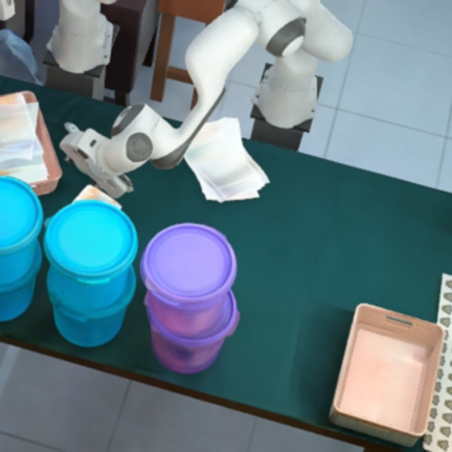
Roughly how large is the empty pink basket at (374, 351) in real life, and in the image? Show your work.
Real size: about 28.1 cm
Edge pixels: (377, 424), (404, 315)
Size in pixels = sqrt((404 - 377)^2 + (424 - 315)^2) = 112 px
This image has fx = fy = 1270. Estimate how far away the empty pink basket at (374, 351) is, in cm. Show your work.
Depth = focal length * real size / size in pixels = 1270 * 28.1 / 112 = 318.6 cm
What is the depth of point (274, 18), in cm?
296.4
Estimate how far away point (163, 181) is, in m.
3.437
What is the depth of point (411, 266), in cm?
332.3
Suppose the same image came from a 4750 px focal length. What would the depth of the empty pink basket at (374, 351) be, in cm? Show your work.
Depth = focal length * real size / size in pixels = 4750 * 28.1 / 112 = 1191.7 cm
